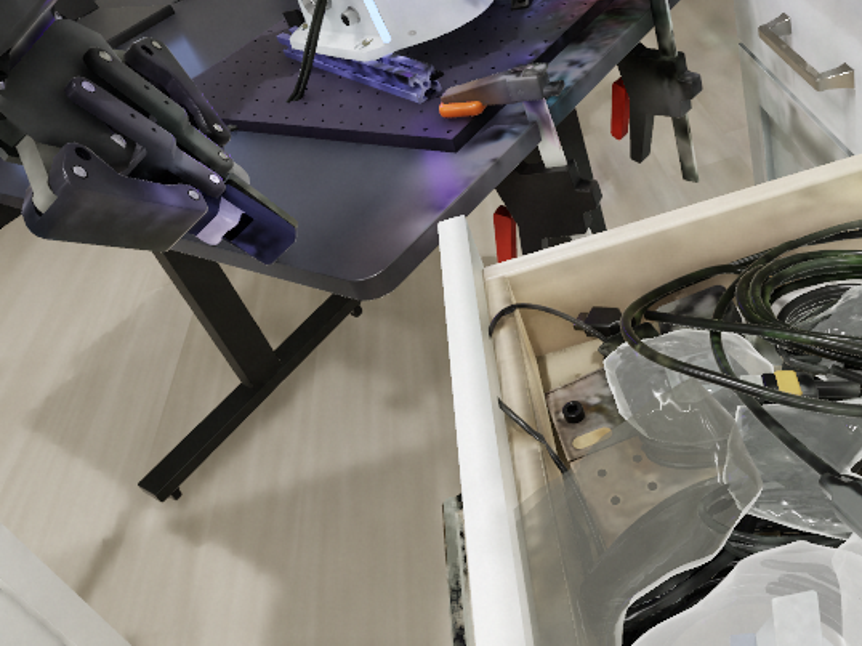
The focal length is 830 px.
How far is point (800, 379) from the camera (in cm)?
43.2
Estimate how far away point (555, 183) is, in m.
0.681
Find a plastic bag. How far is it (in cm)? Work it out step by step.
Location: (608, 557)
Edges: (528, 614), (741, 438)
Size in the image = sqrt((741 - 528)**2 + (614 - 438)**2) = 276 px
Physical size ~ 12.0 cm
Depth = focal length * physical size / size in the image = 830 * 12.0 / 276 = 36.1 cm
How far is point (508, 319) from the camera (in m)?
0.497
